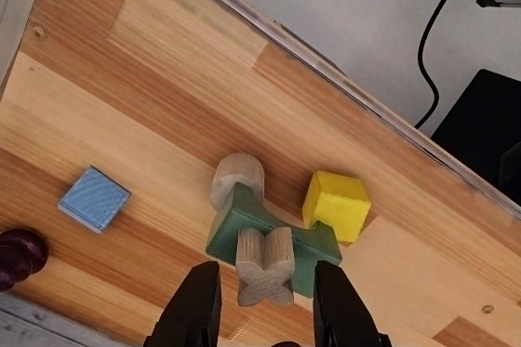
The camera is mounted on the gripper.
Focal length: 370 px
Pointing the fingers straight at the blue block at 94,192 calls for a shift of 102 mm to the left and 6 mm up.
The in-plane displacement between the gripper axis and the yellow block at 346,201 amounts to 42 mm to the right and 11 mm up.
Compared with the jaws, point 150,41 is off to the left.
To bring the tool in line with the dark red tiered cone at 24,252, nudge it left.
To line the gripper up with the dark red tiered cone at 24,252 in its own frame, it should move 150 mm to the left and 33 mm down.
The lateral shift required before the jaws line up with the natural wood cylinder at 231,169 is 19 mm to the left.
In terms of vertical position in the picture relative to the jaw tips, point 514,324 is further down.
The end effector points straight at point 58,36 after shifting 107 mm to the left and 91 mm up.
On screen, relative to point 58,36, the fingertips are lower.
